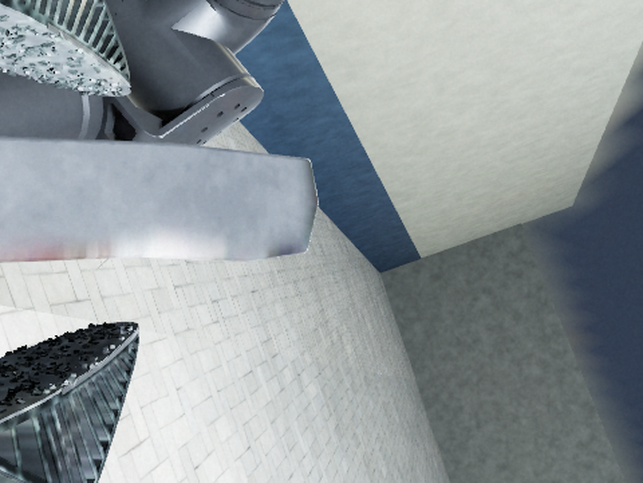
For alignment with the surface at [15, 114], what lateral step should the arm take?
a) right: 7.8 inches b) left: 7.8 inches
-> b
In the wrist view, how should the gripper be shifted to sit in line with the surface at [215, 248]?
-> right: 0.8 inches, down: 0.4 inches
For the hand to aim right at the surface at [202, 136], up or down according to its camera?
a) down b) up
-> b
How far does the arm still need to advance before the fingertips are even with the surface at [202, 136]?
a) 38.3 inches b) 9.8 inches c) 15.4 inches d) 24.3 inches
-> c
